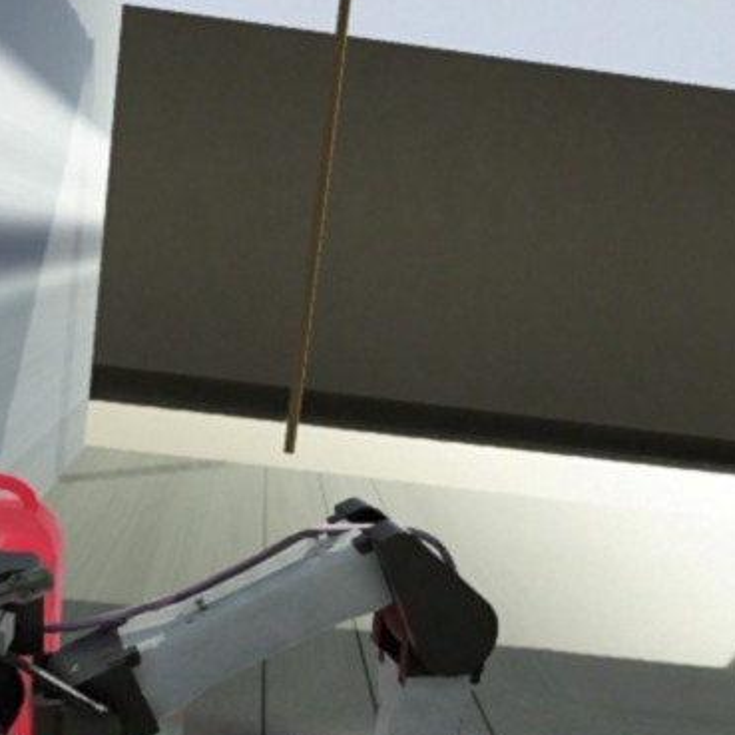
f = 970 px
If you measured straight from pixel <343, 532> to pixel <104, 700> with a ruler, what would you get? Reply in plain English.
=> roughly 19.6 centimetres
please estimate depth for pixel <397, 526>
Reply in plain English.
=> Depth: 65.3 centimetres.
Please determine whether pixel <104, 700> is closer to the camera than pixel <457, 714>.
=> yes
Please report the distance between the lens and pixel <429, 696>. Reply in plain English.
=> It's roughly 67.9 centimetres from the lens.
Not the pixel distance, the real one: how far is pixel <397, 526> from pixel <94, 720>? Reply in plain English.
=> About 23.2 centimetres, straight-line.
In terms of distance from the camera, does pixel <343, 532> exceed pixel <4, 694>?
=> yes
